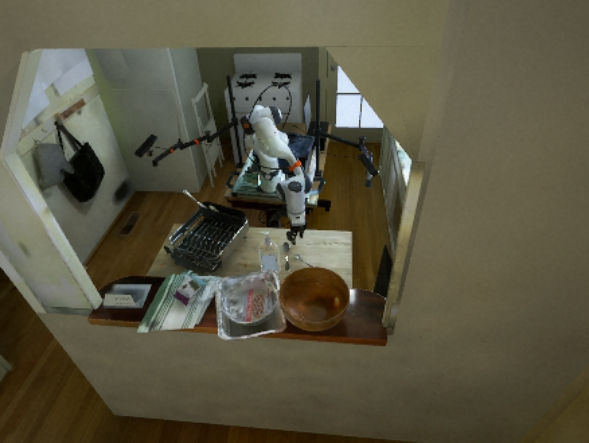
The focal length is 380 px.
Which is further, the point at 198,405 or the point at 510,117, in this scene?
the point at 198,405

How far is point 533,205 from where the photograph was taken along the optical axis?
41.81 inches

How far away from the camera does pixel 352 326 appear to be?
1520 mm

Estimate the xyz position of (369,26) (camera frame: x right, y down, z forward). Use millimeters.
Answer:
(162, -423, 808)

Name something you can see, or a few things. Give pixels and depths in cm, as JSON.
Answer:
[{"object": "aluminum foil tray", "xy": [245, 331], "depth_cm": 151.3}, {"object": "wooden bowl", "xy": [319, 290], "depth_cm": 162.1}, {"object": "dish rack", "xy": [184, 226], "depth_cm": 210.8}, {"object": "dark grey utensil holder", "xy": [223, 212], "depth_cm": 216.0}, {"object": "green white striped towel", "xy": [166, 309], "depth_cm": 160.2}, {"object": "papers", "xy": [113, 300], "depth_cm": 164.9}]

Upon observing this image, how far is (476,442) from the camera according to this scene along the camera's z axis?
2110 mm

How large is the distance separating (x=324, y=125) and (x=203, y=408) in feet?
6.820

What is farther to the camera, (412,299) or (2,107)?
(412,299)

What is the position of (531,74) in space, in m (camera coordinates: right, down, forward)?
(0.527, -0.326, 0.835)

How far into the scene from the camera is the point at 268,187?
240.0 cm

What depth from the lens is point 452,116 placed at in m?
0.914

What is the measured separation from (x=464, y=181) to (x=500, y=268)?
390mm

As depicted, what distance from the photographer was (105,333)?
68.03 inches

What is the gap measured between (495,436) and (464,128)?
1875 millimetres

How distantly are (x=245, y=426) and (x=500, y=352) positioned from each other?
4.917 ft

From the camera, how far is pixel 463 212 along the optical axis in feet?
3.606

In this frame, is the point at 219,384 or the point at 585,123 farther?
the point at 219,384

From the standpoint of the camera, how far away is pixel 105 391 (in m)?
2.134
